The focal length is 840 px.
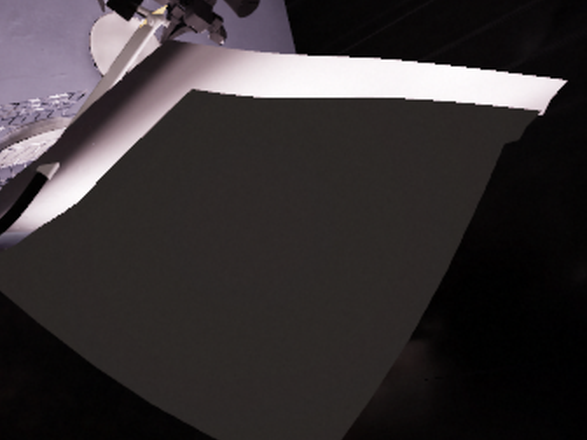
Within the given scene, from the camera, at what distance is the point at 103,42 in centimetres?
166.2

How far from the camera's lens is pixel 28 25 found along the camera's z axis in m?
1.559

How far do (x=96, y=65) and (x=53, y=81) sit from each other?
92 mm

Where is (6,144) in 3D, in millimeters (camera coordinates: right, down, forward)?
(-458, -121, 1316)

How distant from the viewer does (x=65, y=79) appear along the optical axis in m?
1.582

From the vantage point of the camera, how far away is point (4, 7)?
60.33 inches

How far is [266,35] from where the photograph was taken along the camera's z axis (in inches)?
79.30

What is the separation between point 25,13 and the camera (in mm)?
1561

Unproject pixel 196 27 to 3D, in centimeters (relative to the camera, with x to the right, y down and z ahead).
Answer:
(-18.9, -37.4, 162.2)

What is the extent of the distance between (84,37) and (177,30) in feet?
0.606

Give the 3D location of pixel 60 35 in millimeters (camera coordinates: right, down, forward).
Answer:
(-451, -356, 1602)

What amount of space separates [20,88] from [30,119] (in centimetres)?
6.1

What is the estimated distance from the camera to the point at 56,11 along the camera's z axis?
63.46 inches

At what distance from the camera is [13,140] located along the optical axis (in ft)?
4.306

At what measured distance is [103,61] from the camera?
1648mm
